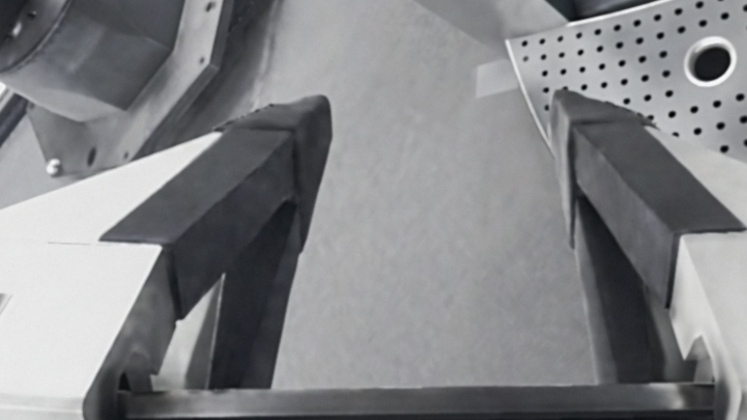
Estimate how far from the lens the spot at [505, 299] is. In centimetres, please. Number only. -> 40
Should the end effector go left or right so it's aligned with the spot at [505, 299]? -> right
